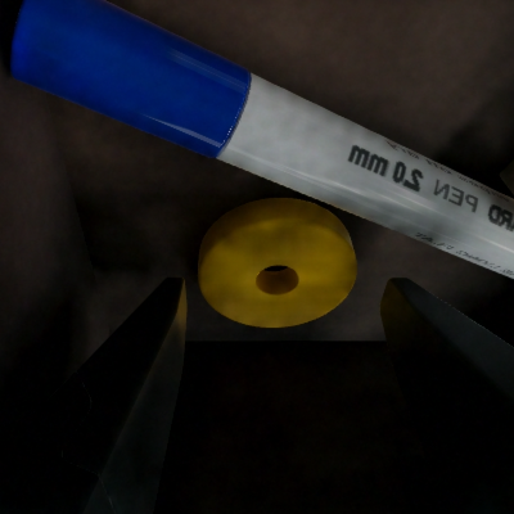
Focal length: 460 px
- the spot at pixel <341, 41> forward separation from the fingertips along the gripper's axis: 0.9 centimeters
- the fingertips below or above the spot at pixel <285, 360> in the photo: above
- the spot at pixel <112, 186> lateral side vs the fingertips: left
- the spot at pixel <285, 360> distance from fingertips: 3.5 centimeters
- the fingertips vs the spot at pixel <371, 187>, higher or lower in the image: lower
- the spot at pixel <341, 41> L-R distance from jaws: 0.6 centimeters right
